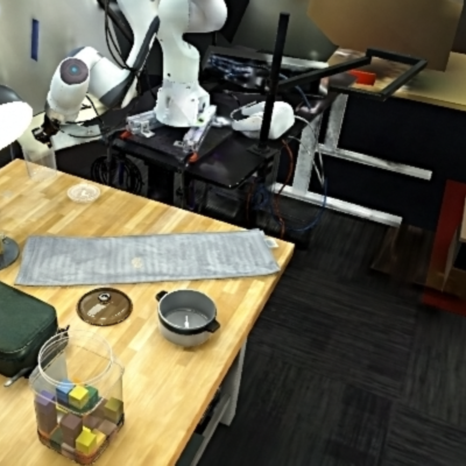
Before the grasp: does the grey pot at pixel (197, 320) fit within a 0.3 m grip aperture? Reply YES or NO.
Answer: YES
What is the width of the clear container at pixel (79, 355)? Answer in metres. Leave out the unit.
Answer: 0.15
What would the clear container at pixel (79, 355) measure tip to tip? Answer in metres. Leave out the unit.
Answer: 0.22
